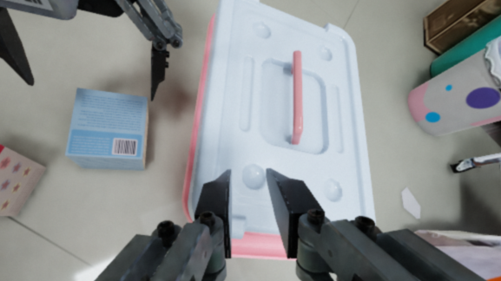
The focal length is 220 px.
[request] Compute the displacement from the fingertips to point (x=199, y=179) in the end-effector frame.
[a] 3.7 centimeters right, 2.1 centimeters down, 3.4 centimeters forward
[b] 3.7 centimeters right, 2.1 centimeters up, 3.4 centimeters forward
[c] 3.7 centimeters left, 2.1 centimeters up, 3.4 centimeters forward
[d] 3.7 centimeters left, 2.1 centimeters down, 3.4 centimeters forward
[reply] d
[request] What do the fingertips have to move, sideways, up/down and forward/back, to reach point (x=11, y=41)?
[a] 17.9 centimeters left, 8.3 centimeters up, 5.3 centimeters forward
[b] 17.9 centimeters right, 8.3 centimeters up, 5.3 centimeters forward
[c] 17.9 centimeters right, 8.3 centimeters down, 5.3 centimeters forward
[d] 17.9 centimeters left, 8.3 centimeters down, 5.3 centimeters forward
[reply] a
[request] Which way should the end effector shift to line up with the light blue box at pixel (x=108, y=133), left or right?
[a] right
[b] left
[reply] b
[request] How far left or right of the fingertips is point (x=221, y=110)?
[a] 2.1 centimeters right
[b] 2.1 centimeters left
[reply] b
[request] Measure how far point (x=221, y=110) sits above or below the gripper's centerline in the wrist view.
[a] 2.9 centimeters up
[b] 2.9 centimeters down
[reply] a
